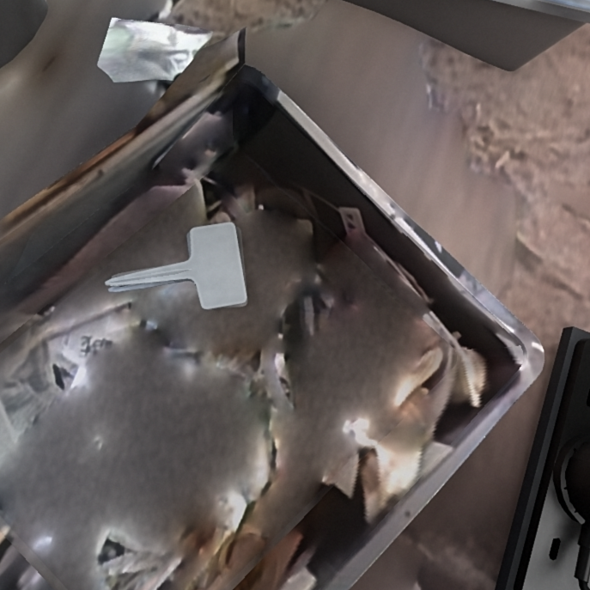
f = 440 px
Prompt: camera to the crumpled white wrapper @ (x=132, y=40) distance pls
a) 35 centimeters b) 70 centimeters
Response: a

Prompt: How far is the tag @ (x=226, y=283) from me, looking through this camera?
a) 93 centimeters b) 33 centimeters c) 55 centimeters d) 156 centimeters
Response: b

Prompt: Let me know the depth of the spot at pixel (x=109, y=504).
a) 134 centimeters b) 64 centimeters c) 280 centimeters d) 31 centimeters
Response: d

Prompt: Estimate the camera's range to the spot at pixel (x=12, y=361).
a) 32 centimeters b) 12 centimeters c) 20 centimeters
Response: a

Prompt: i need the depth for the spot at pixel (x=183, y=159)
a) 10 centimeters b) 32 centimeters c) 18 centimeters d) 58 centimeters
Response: b

